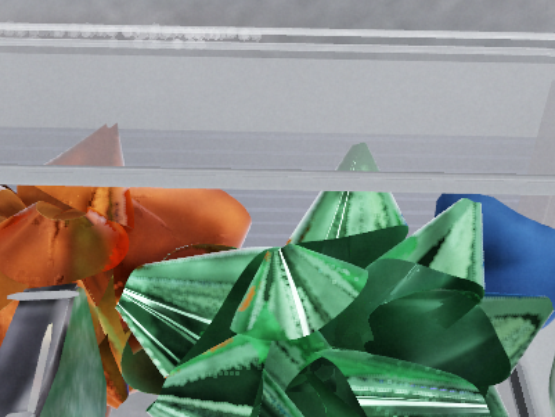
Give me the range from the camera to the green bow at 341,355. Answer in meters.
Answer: 0.120m
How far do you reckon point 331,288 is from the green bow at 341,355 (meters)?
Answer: 0.016m
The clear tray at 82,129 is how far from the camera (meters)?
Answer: 0.109m
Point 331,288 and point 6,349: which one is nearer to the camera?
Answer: Point 6,349
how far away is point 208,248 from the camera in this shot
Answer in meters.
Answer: 0.124m
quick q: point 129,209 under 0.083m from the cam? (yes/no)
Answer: No
